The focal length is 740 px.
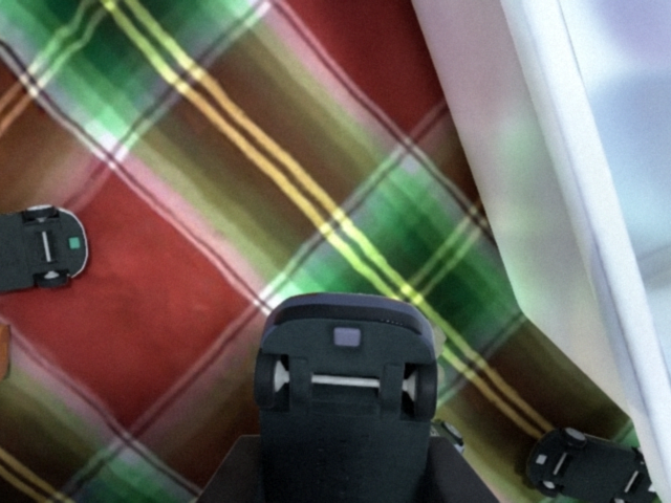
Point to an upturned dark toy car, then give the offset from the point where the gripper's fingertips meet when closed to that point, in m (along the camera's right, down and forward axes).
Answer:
[2,263], offset (-0.112, -0.033, 0.115)

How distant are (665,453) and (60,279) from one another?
0.628 feet

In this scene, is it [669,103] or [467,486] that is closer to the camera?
[467,486]

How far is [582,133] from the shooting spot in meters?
0.15

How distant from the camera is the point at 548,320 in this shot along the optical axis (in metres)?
0.25

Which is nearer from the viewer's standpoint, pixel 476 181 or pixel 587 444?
pixel 476 181

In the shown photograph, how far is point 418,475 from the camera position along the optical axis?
0.12m

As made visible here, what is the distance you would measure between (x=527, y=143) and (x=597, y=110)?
10.1 centimetres

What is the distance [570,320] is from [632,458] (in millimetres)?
112

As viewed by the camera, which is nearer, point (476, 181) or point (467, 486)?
point (467, 486)

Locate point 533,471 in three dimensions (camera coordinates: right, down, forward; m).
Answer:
(0.079, 0.088, 0.298)

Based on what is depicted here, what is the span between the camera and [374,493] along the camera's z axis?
127 millimetres

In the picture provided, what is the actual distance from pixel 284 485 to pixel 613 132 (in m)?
0.21

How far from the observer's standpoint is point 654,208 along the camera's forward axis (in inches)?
11.58

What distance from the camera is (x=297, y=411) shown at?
117 millimetres

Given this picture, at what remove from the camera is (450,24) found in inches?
8.82

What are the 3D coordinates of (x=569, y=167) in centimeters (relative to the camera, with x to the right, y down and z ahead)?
(4.9, -1.7, 15.5)

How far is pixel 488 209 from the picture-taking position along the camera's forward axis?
0.28 m
